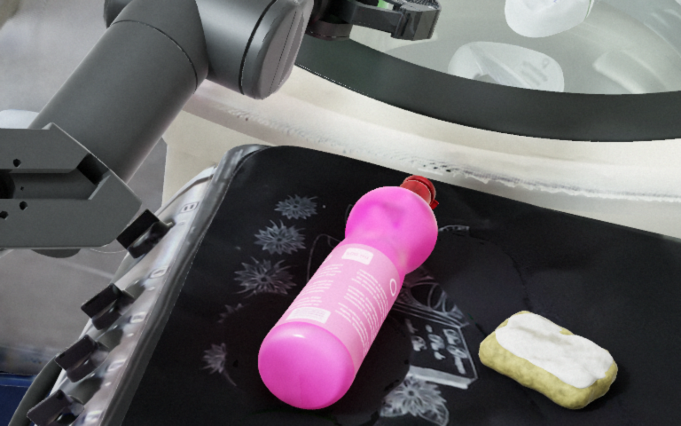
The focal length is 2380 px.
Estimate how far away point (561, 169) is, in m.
2.114
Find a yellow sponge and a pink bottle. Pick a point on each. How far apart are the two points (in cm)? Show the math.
Yellow sponge: pixel (521, 345), depth ~ 176.2 cm
Pink bottle: pixel (381, 229), depth ~ 179.8 cm
Offset in the image plane ~ 13.4 cm
Depth offset = 179.8 - 176.2 = 3.6 cm
Total distance = sqrt(offset in the image plane**2 + depth offset**2) = sqrt(13.4**2 + 3.6**2) = 13.9 cm
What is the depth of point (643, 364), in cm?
180.5
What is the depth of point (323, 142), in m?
2.125
